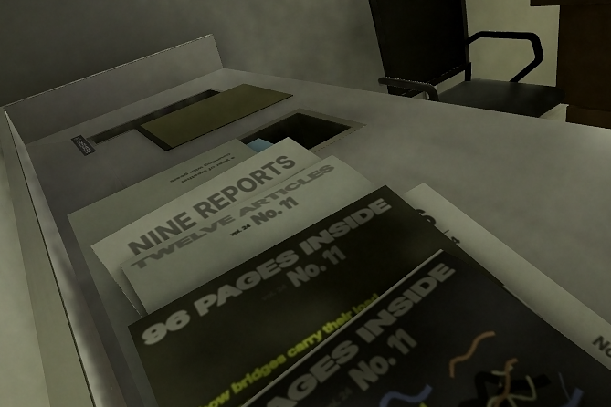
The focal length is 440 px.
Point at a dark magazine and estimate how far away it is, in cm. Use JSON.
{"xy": [207, 334], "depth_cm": 25.9}
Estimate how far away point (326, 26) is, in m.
1.528
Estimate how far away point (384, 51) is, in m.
1.513
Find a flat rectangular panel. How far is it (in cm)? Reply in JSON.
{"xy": [223, 107], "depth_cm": 96.5}
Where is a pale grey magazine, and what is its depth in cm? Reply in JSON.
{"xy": [187, 207], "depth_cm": 36.9}
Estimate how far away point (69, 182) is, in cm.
79.1
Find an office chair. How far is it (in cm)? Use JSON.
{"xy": [401, 3], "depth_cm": 153.2}
